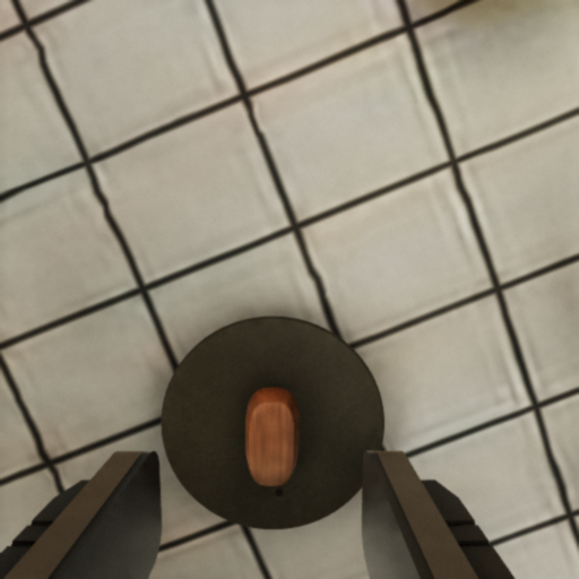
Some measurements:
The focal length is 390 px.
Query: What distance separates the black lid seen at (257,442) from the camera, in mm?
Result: Maybe 95 millimetres.
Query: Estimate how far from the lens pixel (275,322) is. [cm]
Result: I'd estimate 10.1 centimetres.
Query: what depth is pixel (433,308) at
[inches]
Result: Approximately 4.4 inches.
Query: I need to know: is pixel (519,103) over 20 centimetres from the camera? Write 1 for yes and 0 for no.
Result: 0
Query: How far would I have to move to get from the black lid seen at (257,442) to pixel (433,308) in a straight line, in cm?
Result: About 6.1 centimetres, straight-line.
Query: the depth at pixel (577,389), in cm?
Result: Depth: 11.6 centimetres.
